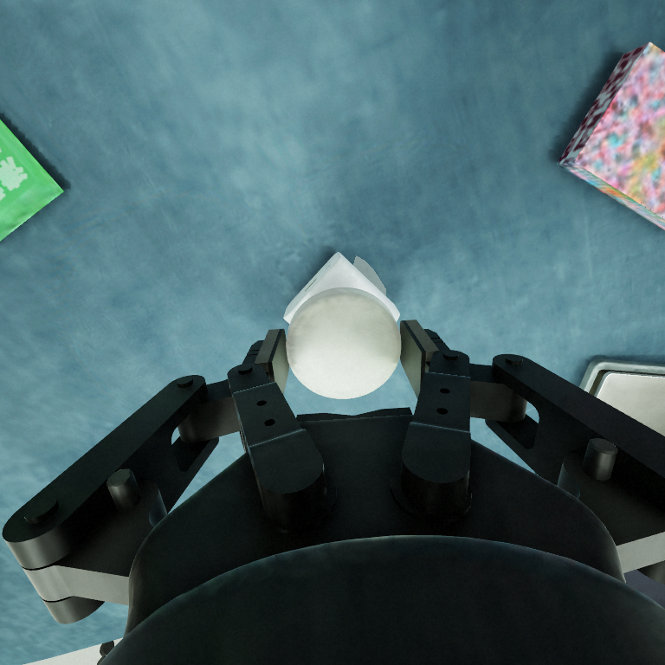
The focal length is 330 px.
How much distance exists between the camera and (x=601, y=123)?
0.173m

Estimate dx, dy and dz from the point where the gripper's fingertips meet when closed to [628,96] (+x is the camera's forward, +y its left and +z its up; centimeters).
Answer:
(1.3, -14.4, 12.6)

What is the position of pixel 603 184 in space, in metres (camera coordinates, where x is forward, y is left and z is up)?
(0.187, -0.152, 0.084)

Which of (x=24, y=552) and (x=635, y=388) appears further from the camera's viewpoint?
(x=635, y=388)

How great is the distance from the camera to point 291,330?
151 mm

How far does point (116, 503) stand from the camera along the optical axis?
2.82 inches

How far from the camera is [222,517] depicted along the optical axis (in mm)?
62

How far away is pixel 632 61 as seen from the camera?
0.545ft

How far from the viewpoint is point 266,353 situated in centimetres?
12.7

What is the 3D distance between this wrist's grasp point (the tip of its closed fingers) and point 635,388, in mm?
224

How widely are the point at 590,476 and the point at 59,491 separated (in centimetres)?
11.3

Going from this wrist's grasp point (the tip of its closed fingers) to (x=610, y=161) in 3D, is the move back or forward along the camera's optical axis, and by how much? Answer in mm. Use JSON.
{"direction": "forward", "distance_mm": 24}

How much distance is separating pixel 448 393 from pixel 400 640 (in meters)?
0.067

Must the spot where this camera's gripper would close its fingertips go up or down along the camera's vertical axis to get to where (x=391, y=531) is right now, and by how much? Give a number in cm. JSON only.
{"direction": "down", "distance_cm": 2.7}

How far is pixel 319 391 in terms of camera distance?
0.162m

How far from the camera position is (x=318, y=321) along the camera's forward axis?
0.487 feet

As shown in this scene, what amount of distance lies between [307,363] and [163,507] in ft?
0.286

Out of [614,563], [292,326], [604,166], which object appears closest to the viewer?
[614,563]

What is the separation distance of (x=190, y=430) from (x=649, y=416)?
1.016ft

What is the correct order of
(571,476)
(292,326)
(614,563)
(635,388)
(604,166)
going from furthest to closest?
(635,388)
(604,166)
(292,326)
(571,476)
(614,563)

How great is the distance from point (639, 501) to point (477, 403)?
4.6cm

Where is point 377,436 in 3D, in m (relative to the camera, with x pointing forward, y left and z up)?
(0.079, -0.011, -0.025)

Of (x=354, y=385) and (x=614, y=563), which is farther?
(x=354, y=385)

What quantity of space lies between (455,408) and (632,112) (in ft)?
0.669

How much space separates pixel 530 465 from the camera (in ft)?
0.317

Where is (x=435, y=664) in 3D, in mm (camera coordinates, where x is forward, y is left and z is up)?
(20, -6, -20)

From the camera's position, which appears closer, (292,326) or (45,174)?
(292,326)
